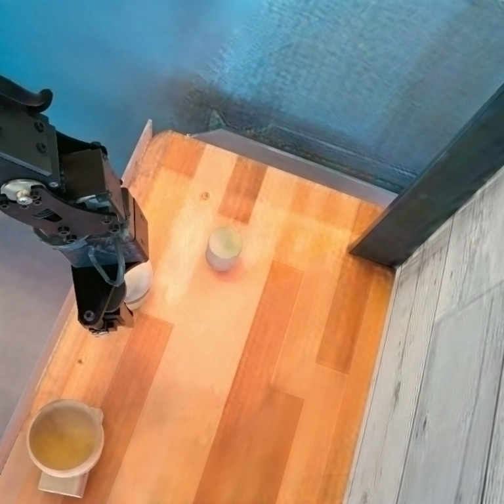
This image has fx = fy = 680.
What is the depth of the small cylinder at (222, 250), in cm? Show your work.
Physical span ≈ 4.0 cm
Edge pixels: (216, 270), (230, 227)
Apparent span = √((230 − 216)² + (270 − 227)²) = 45 px
Distance from the camera = focal length × physical span ÷ apparent span = 680 × 4.0 ÷ 45 = 60.4 cm
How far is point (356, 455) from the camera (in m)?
0.527
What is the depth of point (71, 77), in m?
0.710
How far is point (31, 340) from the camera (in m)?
1.060
